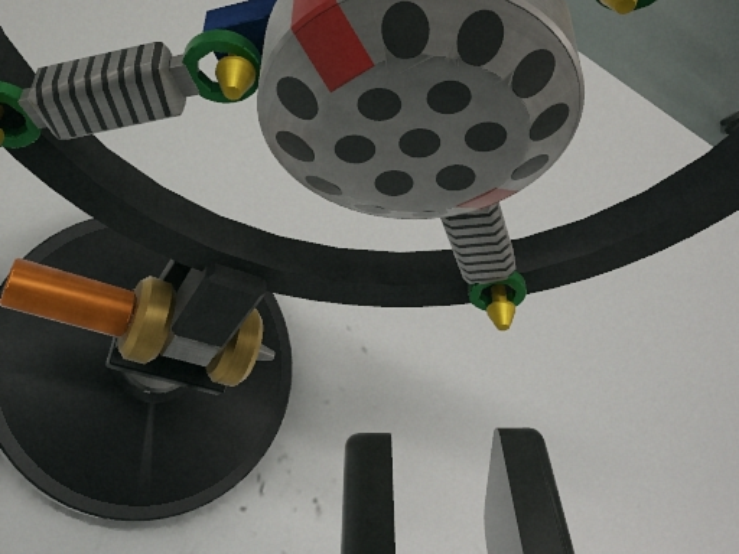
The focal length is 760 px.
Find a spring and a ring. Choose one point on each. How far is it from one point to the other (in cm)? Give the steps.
Spring: pixel (107, 81), depth ≈ 16.9 cm
Ring: pixel (116, 192), depth ≈ 21.0 cm
Offset in the image plane ≈ 2.3 cm
Depth offset = 21.0 − 16.9 = 4.1 cm
Straight-line distance = √(offset in the image plane² + depth offset²) = √(2.3² + 4.1²) = 4.7 cm
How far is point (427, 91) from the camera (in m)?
0.133
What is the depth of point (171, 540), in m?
0.324
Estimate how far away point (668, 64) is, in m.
1.881
